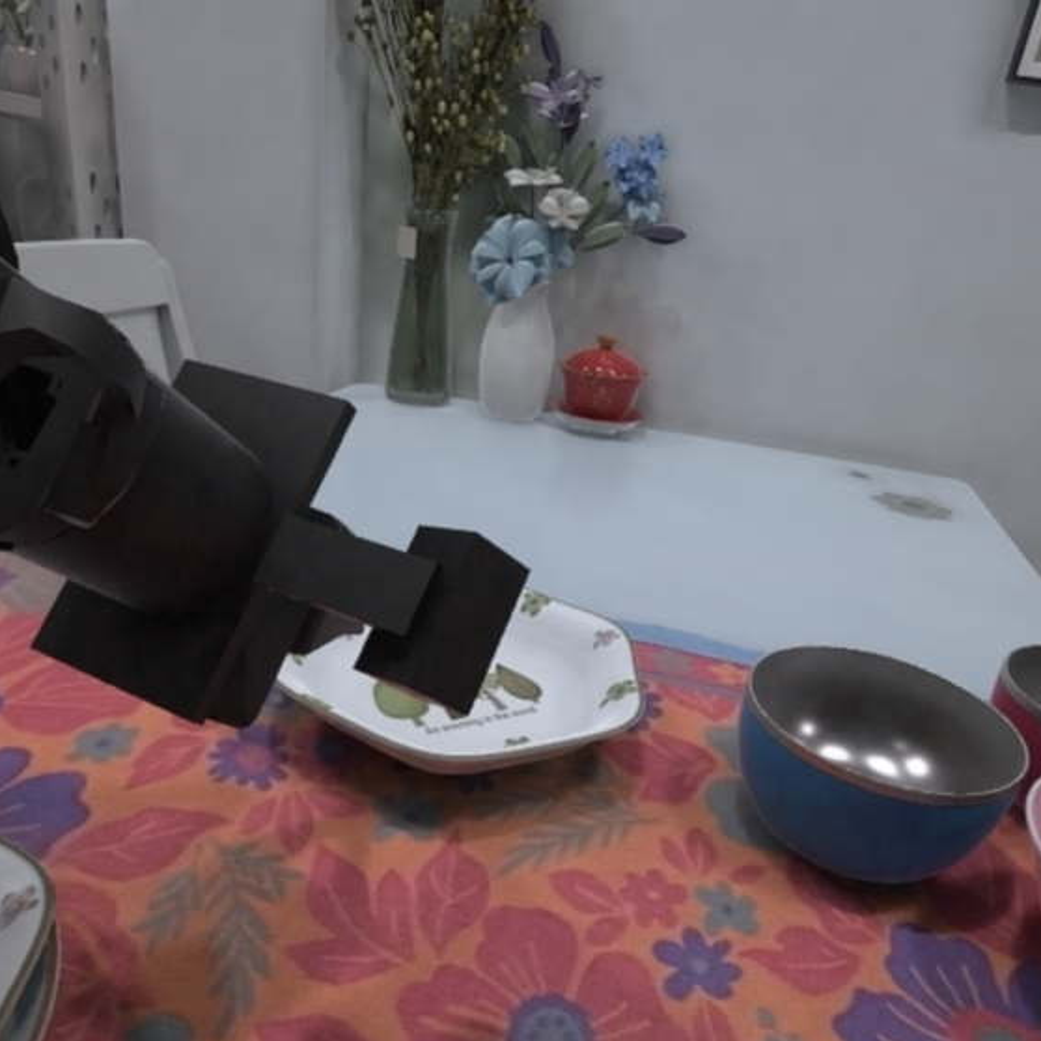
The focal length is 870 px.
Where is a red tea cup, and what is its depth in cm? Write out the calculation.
Location: (609, 398)
Opposite edges: (563, 387), (635, 397)
Size in pixels = √((635 − 563)² + (397 − 387)²) = 73 px
Actual size ≈ 8.8 cm
Depth = focal length × actual size / size in pixels = 870 × 8.8 / 73 = 104.9 cm
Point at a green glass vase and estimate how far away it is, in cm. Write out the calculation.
Location: (416, 331)
Opposite edges: (416, 406), (433, 209)
Size in pixels = √((433 − 416)² + (406 − 209)²) = 198 px
Actual size ≈ 22.6 cm
Depth = focal length × actual size / size in pixels = 870 × 22.6 / 198 = 99.3 cm
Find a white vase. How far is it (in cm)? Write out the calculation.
Location: (519, 372)
Opposite edges: (481, 349), (554, 349)
Size in pixels = 554 − 481 = 73 px
Actual size ≈ 8.9 cm
Depth = focal length × actual size / size in pixels = 870 × 8.9 / 73 = 106.1 cm
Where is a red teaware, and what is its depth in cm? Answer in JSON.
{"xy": [614, 364], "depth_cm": 102.5}
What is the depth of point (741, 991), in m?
0.325
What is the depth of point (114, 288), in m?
0.851
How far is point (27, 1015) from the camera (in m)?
0.252
